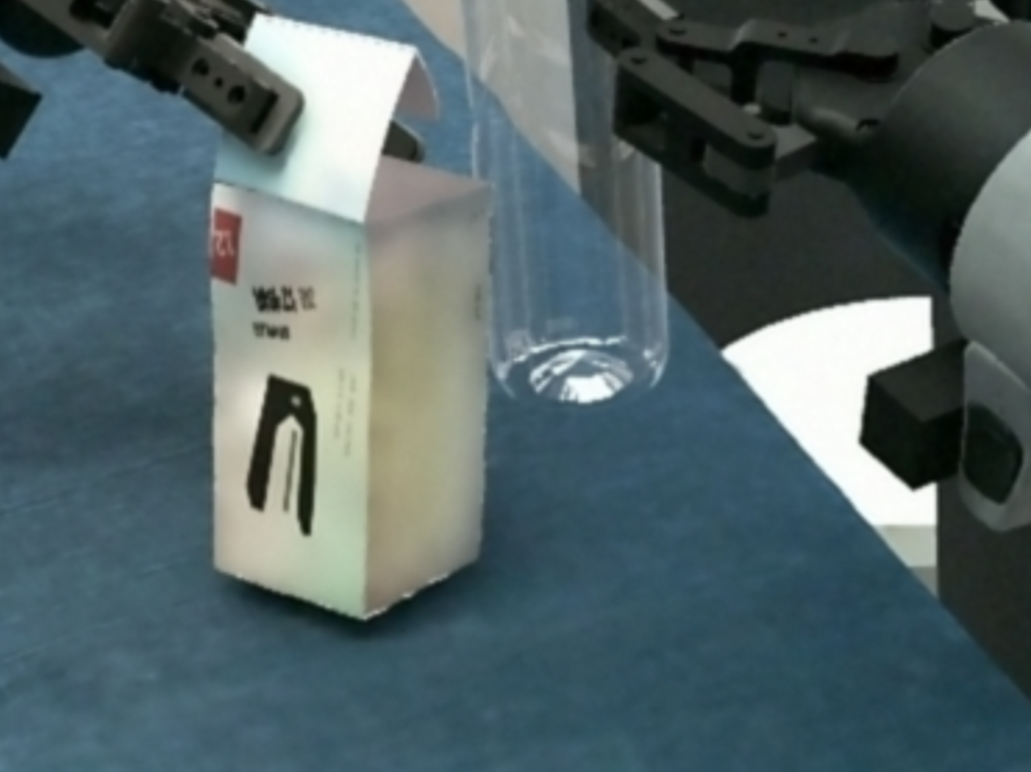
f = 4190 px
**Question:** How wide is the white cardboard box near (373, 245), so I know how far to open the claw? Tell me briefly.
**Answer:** Roughly 8 centimetres.

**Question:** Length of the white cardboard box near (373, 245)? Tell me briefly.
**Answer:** It comes to about 18 centimetres.

